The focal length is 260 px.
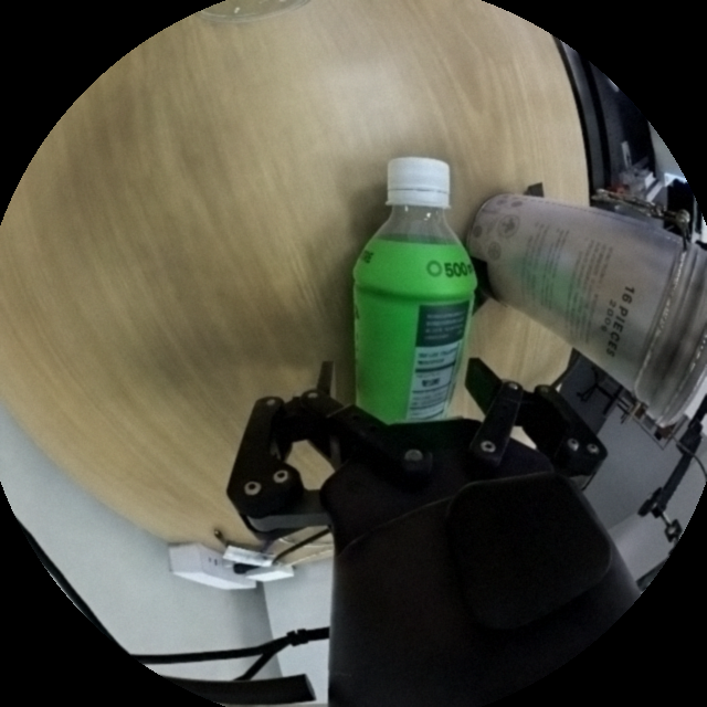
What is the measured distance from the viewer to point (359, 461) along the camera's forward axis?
0.081 meters

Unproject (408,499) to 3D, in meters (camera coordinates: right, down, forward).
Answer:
(0.016, 0.042, 0.065)

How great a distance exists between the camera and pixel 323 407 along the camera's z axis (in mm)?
105

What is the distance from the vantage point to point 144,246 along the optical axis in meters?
0.109

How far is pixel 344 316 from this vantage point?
0.170 meters

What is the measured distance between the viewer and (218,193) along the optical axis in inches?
4.31

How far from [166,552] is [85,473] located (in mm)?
327

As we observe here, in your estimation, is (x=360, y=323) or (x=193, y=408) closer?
(x=360, y=323)

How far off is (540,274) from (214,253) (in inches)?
7.12

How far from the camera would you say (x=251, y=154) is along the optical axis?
103 millimetres

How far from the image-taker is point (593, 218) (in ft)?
0.251

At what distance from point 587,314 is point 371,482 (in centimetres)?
12.0

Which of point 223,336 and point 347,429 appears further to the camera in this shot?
point 223,336

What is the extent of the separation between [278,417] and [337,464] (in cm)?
3.2

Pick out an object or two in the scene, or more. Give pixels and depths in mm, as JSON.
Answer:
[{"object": "white box", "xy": [212, 571], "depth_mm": 281}, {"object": "green tea bottle", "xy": [407, 371], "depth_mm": 125}]

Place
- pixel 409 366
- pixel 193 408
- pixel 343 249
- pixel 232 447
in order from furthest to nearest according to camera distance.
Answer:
1. pixel 232 447
2. pixel 193 408
3. pixel 343 249
4. pixel 409 366

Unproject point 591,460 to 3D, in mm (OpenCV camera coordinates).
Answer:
(89, 40, 62)

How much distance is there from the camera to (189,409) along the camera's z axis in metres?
0.173
